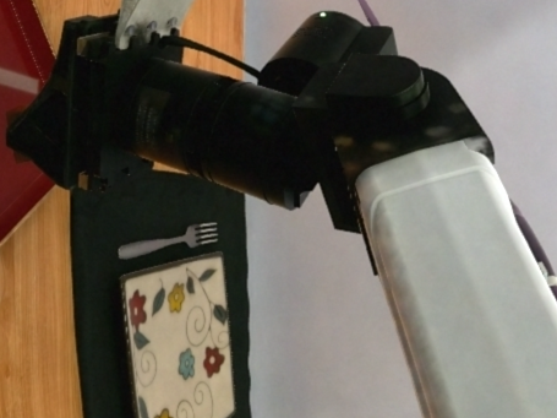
[INFO] range to the point at column 197, row 414: 68 cm
[INFO] range to the point at column 456, row 125: 23 cm
[INFO] range to the rectangular floral plate at pixel column 181, row 297: 67 cm
[INFO] range to the point at column 209, row 380: 71 cm
[INFO] range to the point at column 549, row 174: 74 cm
[INFO] range to the point at column 349, row 260: 84 cm
[INFO] depth of the point at column 20, row 152: 37 cm
[INFO] viewer distance to the point at column 519, row 106: 77 cm
